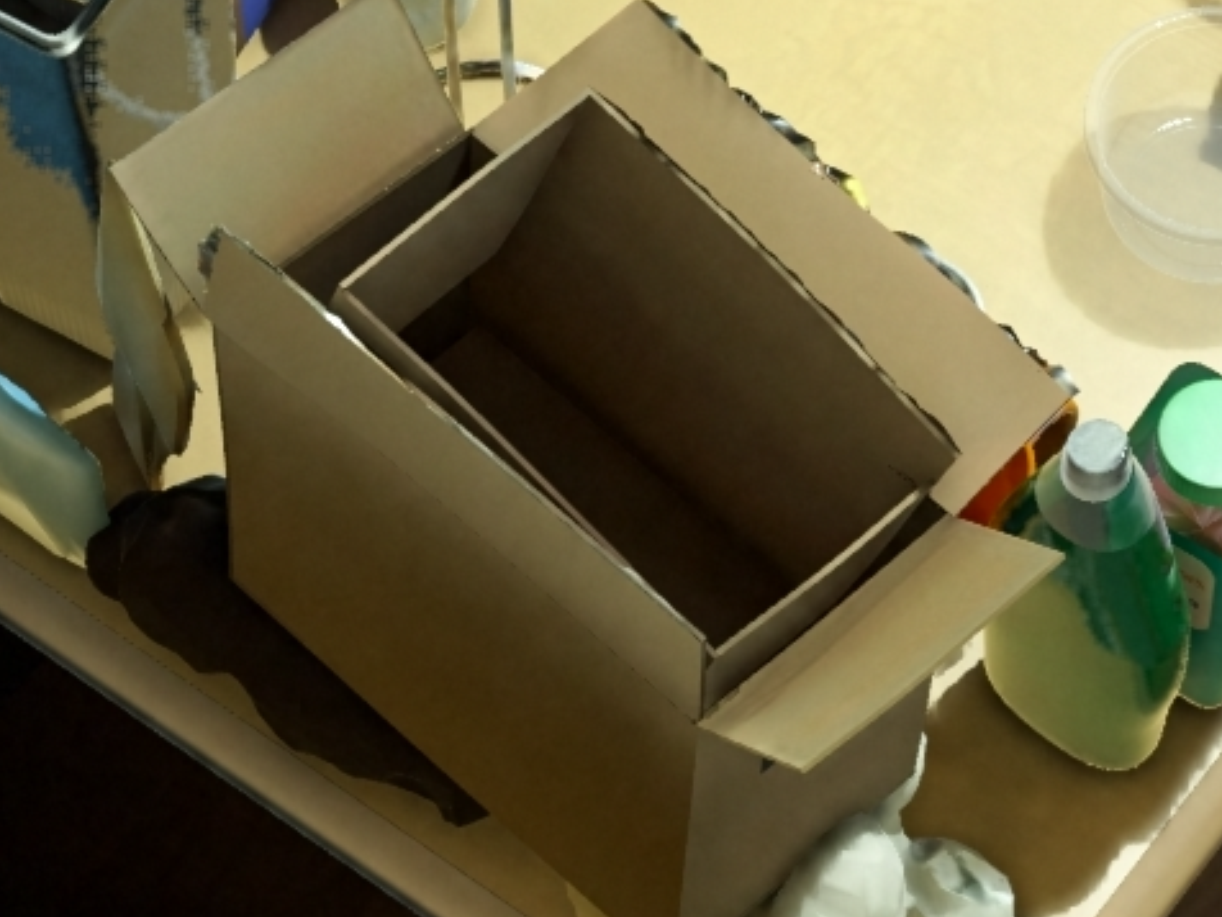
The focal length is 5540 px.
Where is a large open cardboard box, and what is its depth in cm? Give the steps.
Location: (437, 399)
Opposite edges: (223, 89), (923, 722)
Size in pixels = √((923 − 223)² + (722 − 89)²) = 944 px
True size ≈ 43.4 cm
Distance from the camera = focal length × true size / size in pixels = 5540 × 43.4 / 944 = 254.7 cm
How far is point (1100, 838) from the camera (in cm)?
272.9
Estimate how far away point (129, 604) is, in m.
2.712
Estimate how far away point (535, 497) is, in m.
2.352
